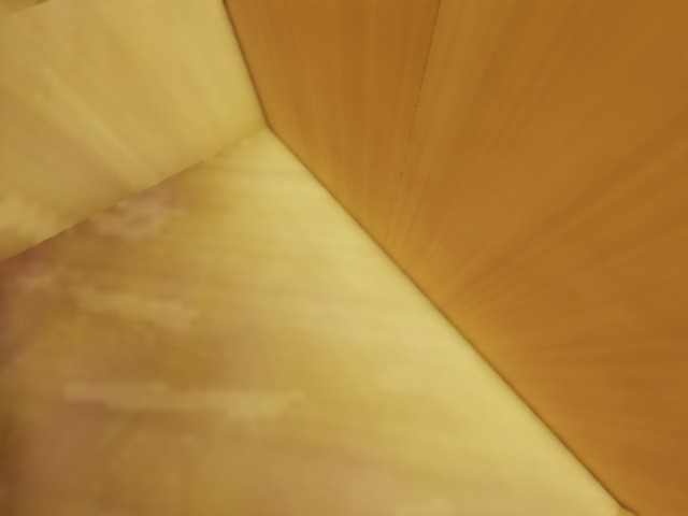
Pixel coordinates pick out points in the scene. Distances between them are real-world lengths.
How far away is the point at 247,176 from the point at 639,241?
52.1 centimetres

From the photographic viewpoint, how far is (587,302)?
0.537ft

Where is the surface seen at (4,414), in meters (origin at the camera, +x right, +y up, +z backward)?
(-0.451, -0.208, -0.329)

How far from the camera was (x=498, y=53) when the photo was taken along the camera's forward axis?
0.414ft

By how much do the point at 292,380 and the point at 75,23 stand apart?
0.520m

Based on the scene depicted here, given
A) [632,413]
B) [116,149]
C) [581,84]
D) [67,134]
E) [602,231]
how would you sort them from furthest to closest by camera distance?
[116,149] → [67,134] → [632,413] → [602,231] → [581,84]

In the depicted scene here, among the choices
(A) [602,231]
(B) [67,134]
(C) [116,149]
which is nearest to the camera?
(A) [602,231]

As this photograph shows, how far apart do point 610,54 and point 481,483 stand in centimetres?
38.1

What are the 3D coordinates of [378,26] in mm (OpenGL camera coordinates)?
(25, 163, -174)

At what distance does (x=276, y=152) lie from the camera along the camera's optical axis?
516mm

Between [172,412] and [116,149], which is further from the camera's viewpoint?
[116,149]

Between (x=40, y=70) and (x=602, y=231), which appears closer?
(x=602, y=231)

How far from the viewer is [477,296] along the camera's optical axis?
0.858ft

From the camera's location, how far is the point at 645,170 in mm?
107

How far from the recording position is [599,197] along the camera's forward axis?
0.412 ft

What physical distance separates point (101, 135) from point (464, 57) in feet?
1.717

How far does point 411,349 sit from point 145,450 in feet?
1.168

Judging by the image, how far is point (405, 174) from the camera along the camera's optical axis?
9.63 inches

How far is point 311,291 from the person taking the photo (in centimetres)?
38.2

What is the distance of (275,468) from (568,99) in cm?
41.0

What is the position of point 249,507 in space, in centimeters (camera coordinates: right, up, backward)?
(-10.5, -28.0, -27.7)

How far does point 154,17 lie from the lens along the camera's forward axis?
0.337 metres

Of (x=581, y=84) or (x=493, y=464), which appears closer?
(x=581, y=84)
